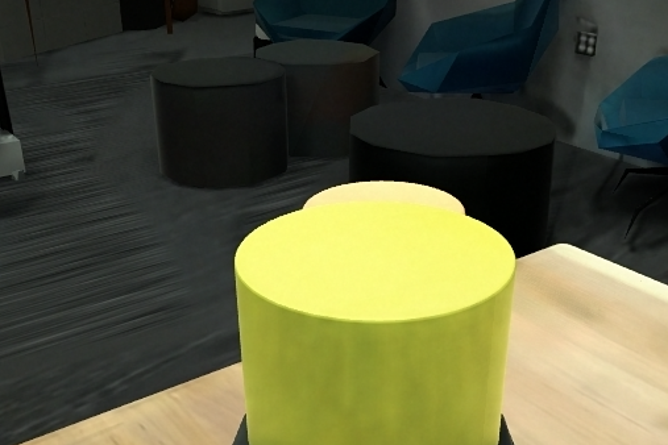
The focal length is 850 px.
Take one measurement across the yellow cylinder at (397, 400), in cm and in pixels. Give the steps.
Actual size ≈ 3.5 cm
Opposite edges: (245, 400), (501, 400)
Size in pixels = 501 − 245 = 256 px
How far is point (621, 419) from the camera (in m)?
0.38
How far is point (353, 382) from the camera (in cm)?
10.4
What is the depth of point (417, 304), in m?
0.10
